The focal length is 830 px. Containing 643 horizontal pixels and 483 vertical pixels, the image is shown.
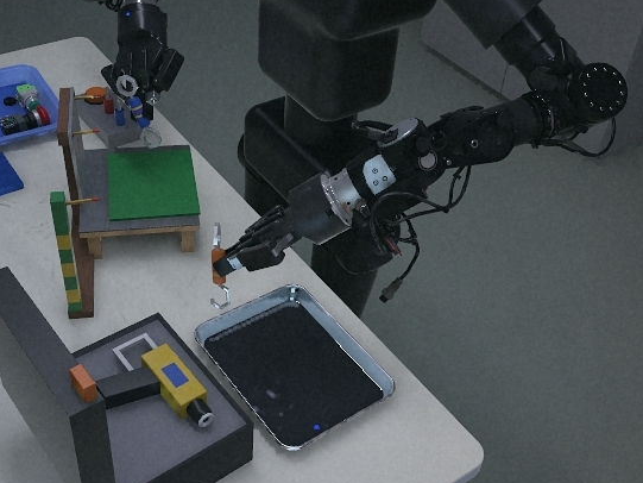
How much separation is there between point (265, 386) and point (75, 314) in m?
0.282

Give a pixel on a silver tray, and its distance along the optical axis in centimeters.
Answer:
[289, 369], 109.7 centimeters

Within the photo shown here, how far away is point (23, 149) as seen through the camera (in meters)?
1.413

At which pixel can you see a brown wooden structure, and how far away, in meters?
(82, 258), 1.207 meters

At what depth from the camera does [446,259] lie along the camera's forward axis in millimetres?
2365

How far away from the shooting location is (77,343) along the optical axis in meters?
1.104

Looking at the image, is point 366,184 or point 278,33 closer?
point 366,184

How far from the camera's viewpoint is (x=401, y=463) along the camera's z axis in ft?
3.289

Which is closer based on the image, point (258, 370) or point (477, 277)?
point (258, 370)

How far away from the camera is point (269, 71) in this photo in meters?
1.336

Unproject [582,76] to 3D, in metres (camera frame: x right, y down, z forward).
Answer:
(0.307, -0.193, 0.974)

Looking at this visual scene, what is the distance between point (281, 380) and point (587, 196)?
1.827 meters

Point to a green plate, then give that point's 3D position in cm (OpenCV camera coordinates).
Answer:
[146,198], at (-25.9, -6.4, 123.2)

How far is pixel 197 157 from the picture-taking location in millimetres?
1433

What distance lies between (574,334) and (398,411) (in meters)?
1.257

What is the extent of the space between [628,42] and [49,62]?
170.1cm

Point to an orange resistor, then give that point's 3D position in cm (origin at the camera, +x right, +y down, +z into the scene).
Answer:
(219, 252), at (-12.5, 1.4, 101.9)

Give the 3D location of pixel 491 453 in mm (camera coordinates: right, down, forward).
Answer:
(385, 480, 1884)

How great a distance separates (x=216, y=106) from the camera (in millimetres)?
2871

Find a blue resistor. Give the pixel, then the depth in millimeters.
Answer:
(143,121), 1207 millimeters

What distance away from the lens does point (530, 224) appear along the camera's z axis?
2.515m
